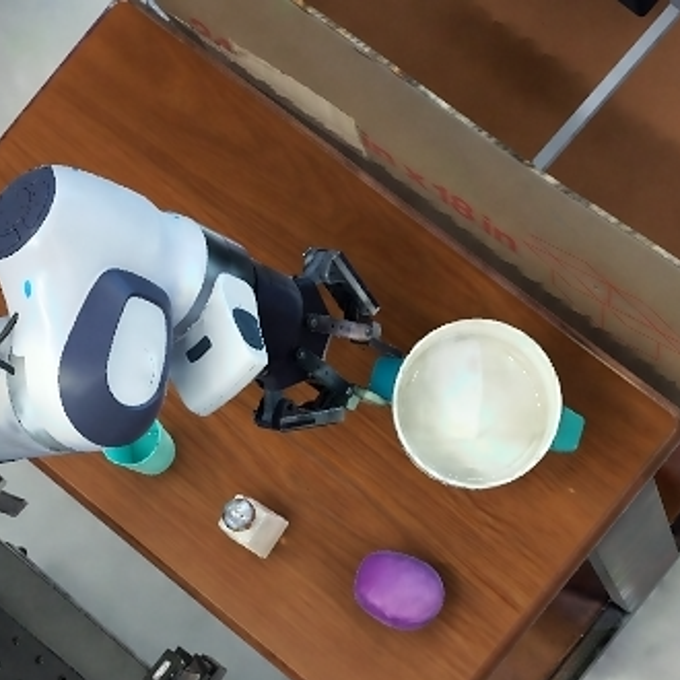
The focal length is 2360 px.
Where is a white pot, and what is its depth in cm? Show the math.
Pixel: (448, 394)
Edges: (437, 327), (515, 478)
Size in the image = √((515 - 437)² + (478 - 327)²) = 170 px
Physical size ≈ 13.3 cm
Distance = focal length × physical size / size in the image = 2360 × 13.3 / 170 = 184.6 cm
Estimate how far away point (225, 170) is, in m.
1.914
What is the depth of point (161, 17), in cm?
195.6
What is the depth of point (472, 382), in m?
1.787
